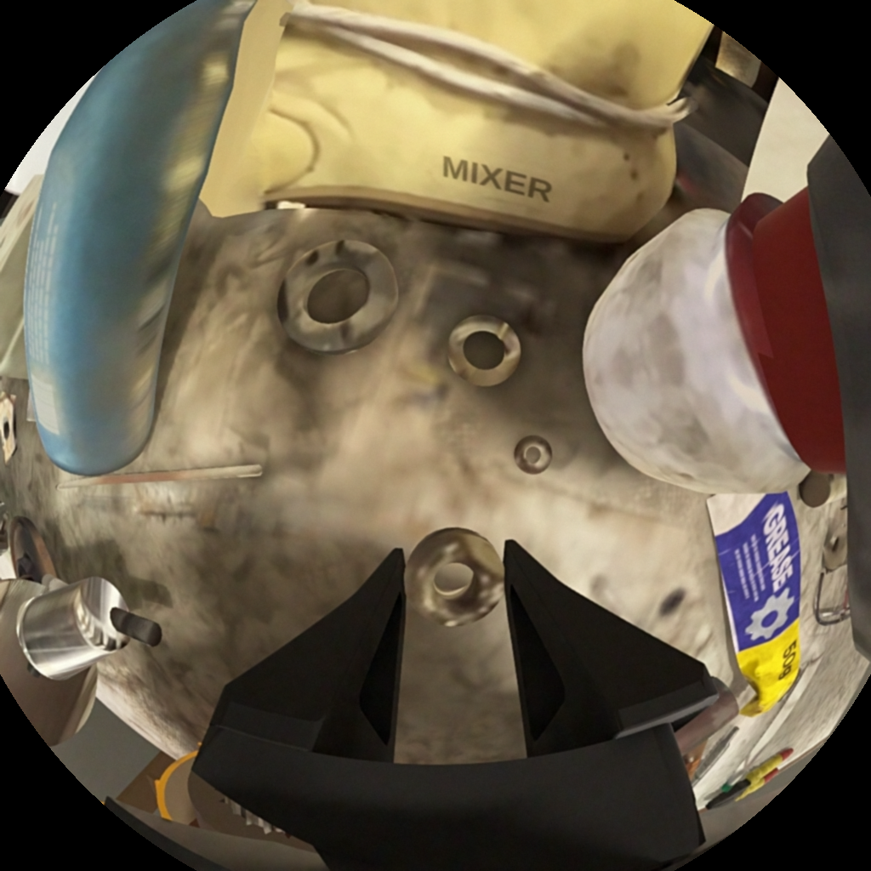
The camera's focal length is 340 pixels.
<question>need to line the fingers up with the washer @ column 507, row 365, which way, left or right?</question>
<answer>right</answer>
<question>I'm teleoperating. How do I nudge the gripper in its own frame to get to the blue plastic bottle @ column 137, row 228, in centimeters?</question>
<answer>11.6 left, 12.1 up, 1.5 forward</answer>
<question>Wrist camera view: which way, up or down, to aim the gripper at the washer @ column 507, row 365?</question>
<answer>up</answer>
